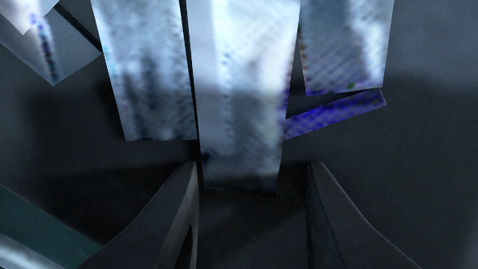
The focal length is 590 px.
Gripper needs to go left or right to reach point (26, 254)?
left

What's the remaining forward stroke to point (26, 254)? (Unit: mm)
204 millimeters

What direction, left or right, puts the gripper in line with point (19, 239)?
left

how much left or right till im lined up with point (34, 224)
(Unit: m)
left: 0.172 meters

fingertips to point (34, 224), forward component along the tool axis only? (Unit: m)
0.210 meters

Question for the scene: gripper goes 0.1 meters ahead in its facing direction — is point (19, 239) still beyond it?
yes

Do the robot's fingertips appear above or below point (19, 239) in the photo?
above

